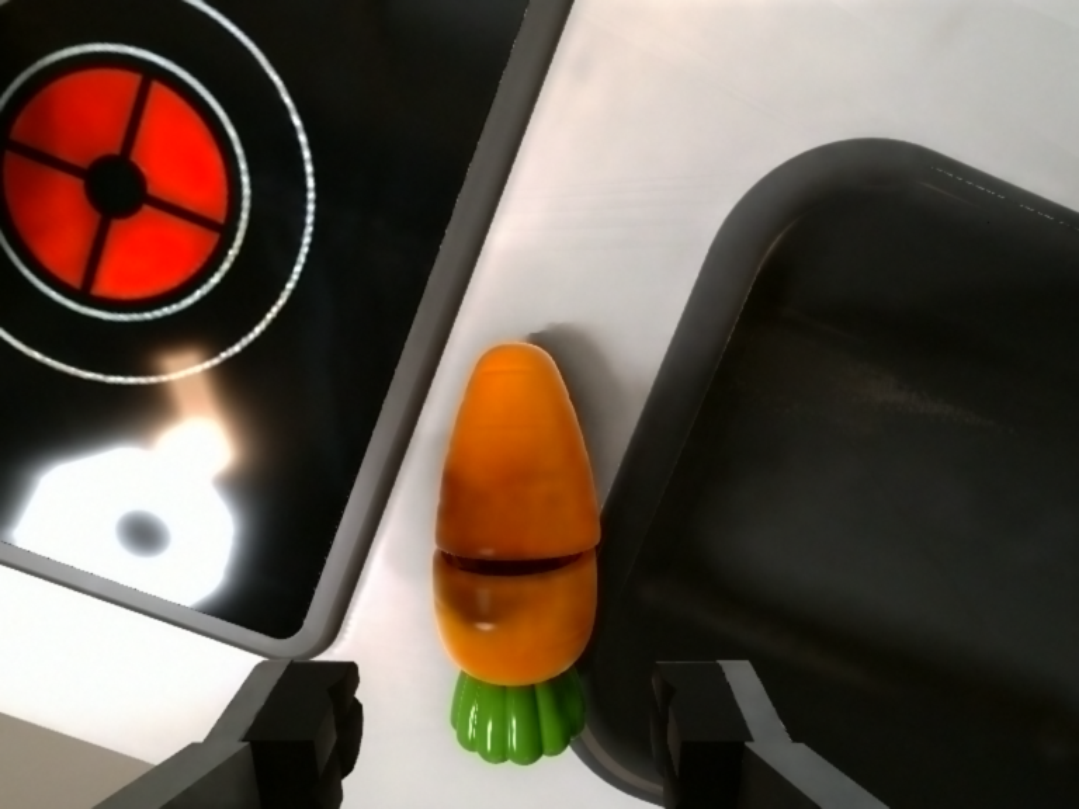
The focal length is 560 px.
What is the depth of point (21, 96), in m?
0.126
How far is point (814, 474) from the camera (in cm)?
20.6
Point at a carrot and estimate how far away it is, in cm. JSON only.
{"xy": [520, 496], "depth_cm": 10.8}
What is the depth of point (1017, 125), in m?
0.133
